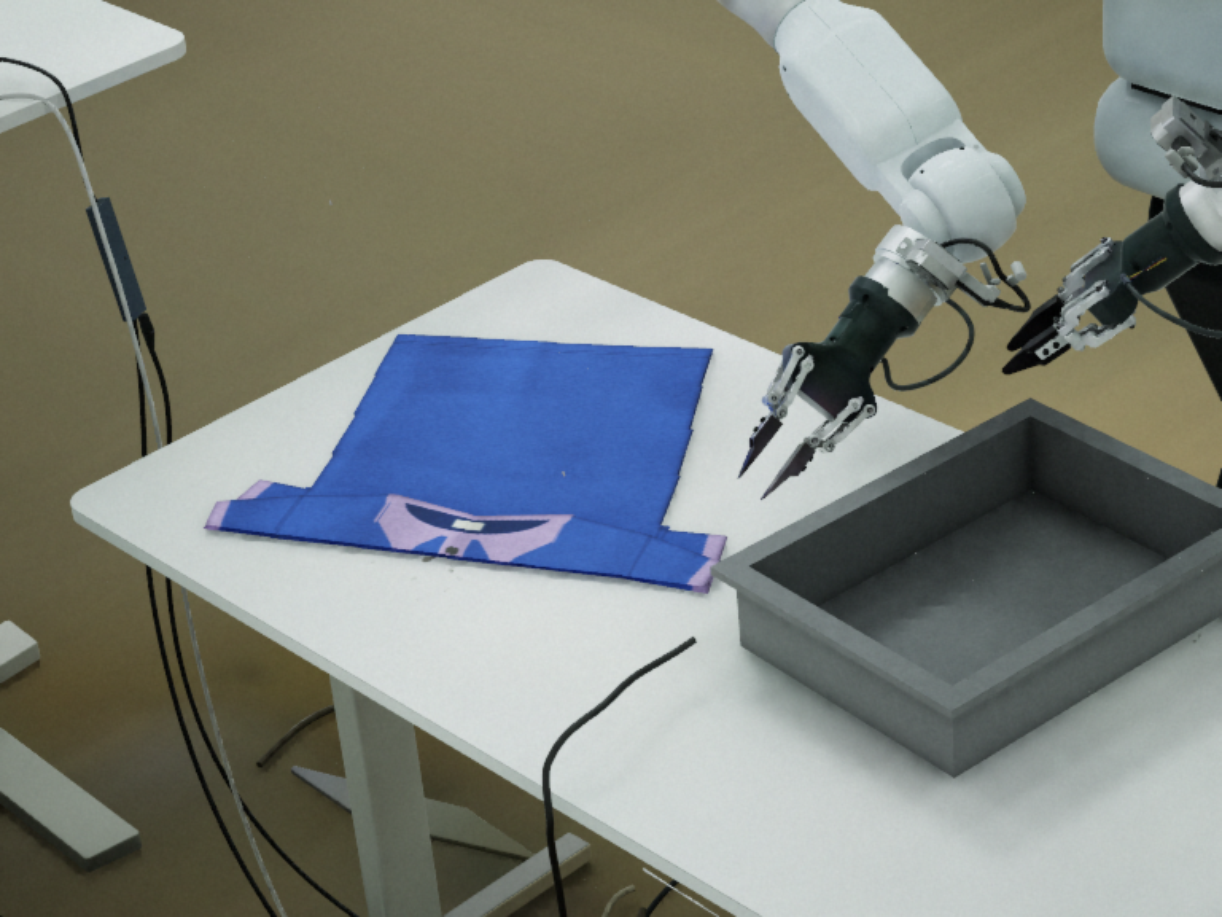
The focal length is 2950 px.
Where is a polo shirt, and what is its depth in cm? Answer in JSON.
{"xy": [465, 435], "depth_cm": 271.7}
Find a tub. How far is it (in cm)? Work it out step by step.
Pixel: (858, 578)
Endpoints: (805, 686), (1198, 479)
Apparent size = √((1198 − 805)² + (686 − 479)²) = 444 px
True size ≈ 37.2 cm
Depth = focal length × true size ÷ apparent size = 2950 × 37.2 ÷ 444 = 247.2 cm
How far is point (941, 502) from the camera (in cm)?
248.7
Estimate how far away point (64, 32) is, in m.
2.907
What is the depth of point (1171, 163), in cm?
217.4
